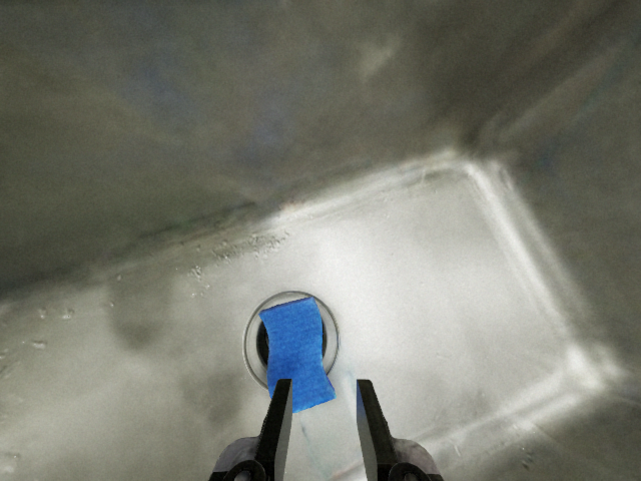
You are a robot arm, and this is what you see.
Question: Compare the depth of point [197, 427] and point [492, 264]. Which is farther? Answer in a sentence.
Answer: Between point [197, 427] and point [492, 264], the greater distance from the camera belongs to point [492, 264].

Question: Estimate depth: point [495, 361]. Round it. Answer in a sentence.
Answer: The distance between the camera and point [495, 361] comes out to 24 cm.

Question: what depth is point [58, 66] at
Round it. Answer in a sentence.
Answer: Point [58, 66] appears at a camera distance of 9 cm.

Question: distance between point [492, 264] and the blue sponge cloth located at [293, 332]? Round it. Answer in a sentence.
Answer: Point [492, 264] and the blue sponge cloth located at [293, 332] are 28 cm apart.

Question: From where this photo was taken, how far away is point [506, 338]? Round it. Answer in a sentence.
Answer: Point [506, 338] sits 24 cm from the camera.

